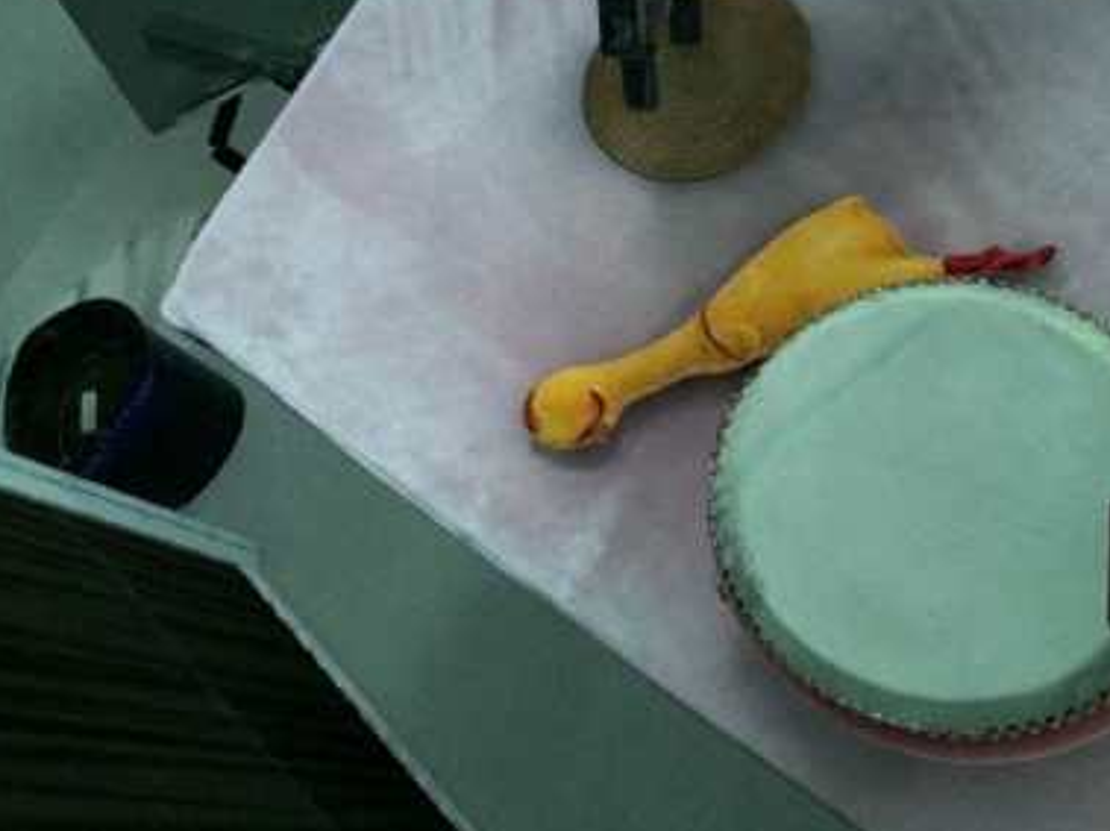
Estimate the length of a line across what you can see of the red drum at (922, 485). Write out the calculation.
Actual span ≈ 21.8 cm
Endpoints: (922, 285), (922, 757)
Apparent span = 757 - 285 = 472 px
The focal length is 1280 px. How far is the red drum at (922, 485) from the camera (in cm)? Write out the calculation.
Depth = focal length · actual span / apparent span = 1280 · 21.8 / 472 = 59.1 cm
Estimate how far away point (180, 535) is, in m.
1.59
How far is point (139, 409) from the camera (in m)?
1.63
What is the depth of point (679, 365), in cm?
76.8
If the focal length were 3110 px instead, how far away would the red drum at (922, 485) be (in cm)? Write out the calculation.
Depth = focal length · actual span / apparent span = 3110 · 21.8 / 472 = 143.6 cm
